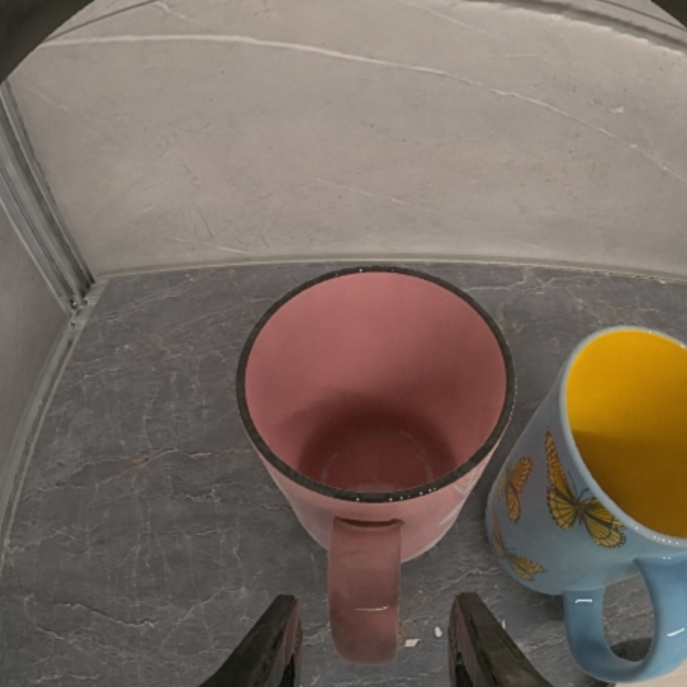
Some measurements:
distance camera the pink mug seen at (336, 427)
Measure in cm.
22.6
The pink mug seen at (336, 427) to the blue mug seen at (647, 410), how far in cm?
15.8
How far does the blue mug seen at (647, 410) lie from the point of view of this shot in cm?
15.9
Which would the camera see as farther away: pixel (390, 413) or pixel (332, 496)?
pixel (390, 413)
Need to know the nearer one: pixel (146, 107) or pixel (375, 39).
pixel (375, 39)
